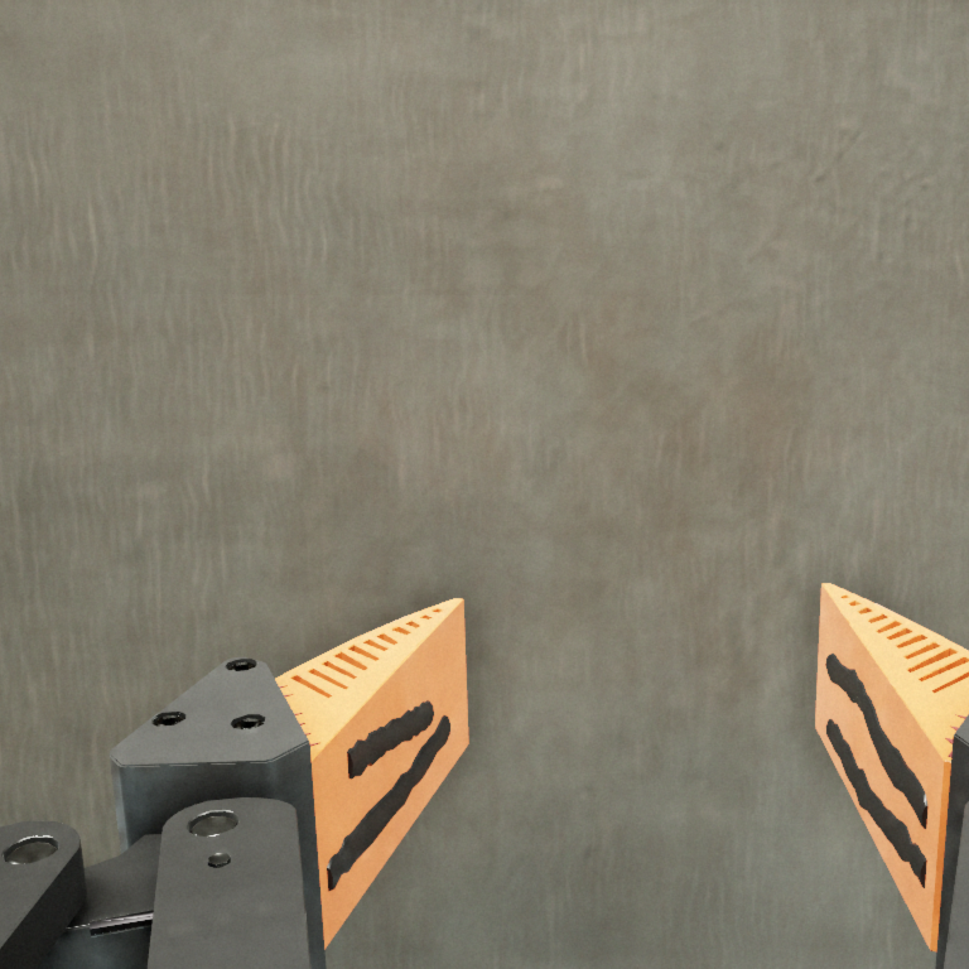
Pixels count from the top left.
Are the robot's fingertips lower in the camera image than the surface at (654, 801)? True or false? False
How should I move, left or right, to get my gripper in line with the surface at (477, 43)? Left
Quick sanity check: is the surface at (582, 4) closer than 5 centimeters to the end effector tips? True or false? False
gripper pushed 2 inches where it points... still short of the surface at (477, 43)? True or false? False
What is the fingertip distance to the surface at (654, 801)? 0.04 meters
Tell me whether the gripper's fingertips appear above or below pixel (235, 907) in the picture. Above
